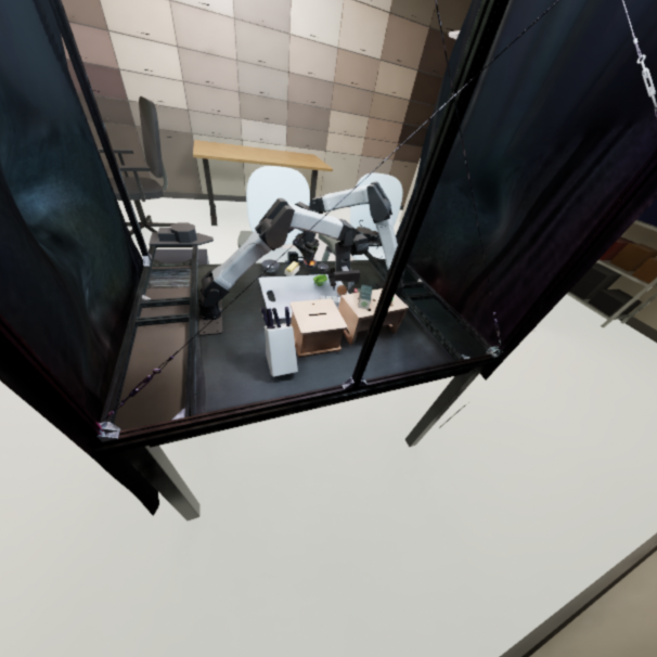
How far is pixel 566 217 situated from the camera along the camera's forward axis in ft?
2.37

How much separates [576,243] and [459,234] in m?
0.47

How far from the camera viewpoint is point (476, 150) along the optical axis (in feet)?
3.17

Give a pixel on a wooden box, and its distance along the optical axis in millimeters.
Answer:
(317, 320), 793 millimeters

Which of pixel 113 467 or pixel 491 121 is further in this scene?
pixel 491 121

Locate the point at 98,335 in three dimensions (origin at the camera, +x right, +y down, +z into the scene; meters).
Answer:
(-0.682, 0.025, 0.771)

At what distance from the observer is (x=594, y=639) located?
779 millimetres

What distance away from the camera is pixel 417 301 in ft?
3.82

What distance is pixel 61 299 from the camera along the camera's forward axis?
0.50 metres

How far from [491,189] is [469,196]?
91 mm

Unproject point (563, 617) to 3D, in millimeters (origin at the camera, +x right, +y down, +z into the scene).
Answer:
(902, 1112, 949)

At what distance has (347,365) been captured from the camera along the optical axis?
0.82 metres

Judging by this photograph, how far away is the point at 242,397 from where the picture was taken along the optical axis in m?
0.68

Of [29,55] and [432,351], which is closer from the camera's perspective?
[29,55]

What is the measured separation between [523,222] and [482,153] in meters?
0.32

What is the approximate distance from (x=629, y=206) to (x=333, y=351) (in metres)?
0.83

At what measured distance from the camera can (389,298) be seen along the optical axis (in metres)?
0.54

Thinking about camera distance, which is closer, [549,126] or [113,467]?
[113,467]
